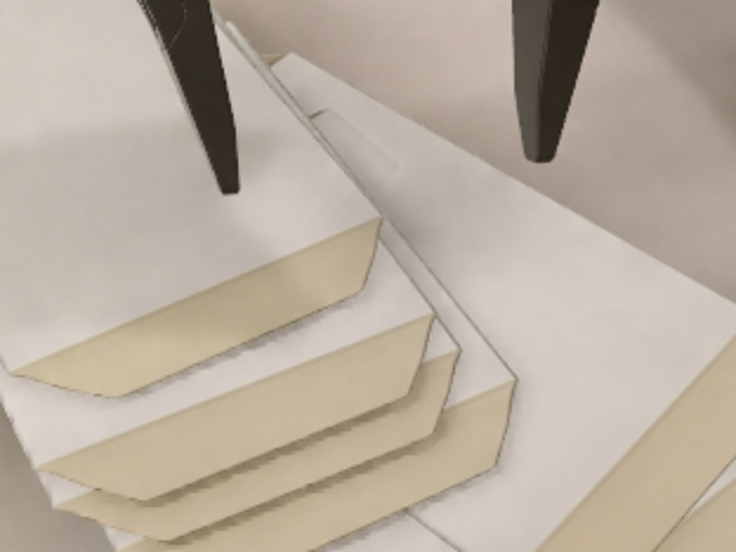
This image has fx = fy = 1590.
Of the spot at (390, 20) and the spot at (55, 274), which sits deeper in the scene? the spot at (390, 20)
How far is the spot at (20, 350) from where the picture was taken? Round it. Don't use digits. thirty-seven centimetres
What's the camera's distance to the spot at (635, 355)? Round it. Don't use digits. thirty-nine centimetres
What's the distance to the spot at (472, 180) from the camera position? Round it. Don't use digits. forty-three centimetres
distance the spot at (390, 20) and the spot at (270, 208)
Round it. Don't use digits. fifteen centimetres
Range to the spot at (270, 208)? Round it. Don't use digits. forty centimetres
